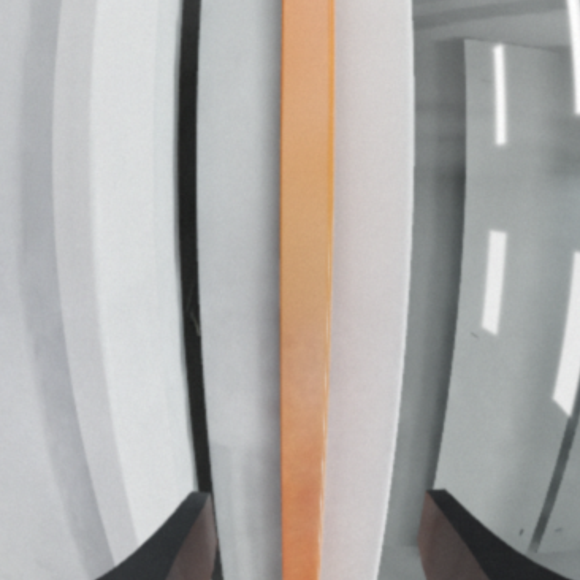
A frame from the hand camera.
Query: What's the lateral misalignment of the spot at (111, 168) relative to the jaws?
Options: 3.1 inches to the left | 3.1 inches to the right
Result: 3.1 inches to the left
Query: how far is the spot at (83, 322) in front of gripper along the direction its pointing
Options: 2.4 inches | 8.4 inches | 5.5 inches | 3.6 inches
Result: 2.4 inches
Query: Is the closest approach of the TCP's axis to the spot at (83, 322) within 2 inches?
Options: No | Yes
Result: No
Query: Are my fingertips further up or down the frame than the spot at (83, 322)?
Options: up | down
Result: down
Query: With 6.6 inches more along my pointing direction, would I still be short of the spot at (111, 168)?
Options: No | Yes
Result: No
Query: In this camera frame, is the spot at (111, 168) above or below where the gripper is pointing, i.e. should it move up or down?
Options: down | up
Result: up
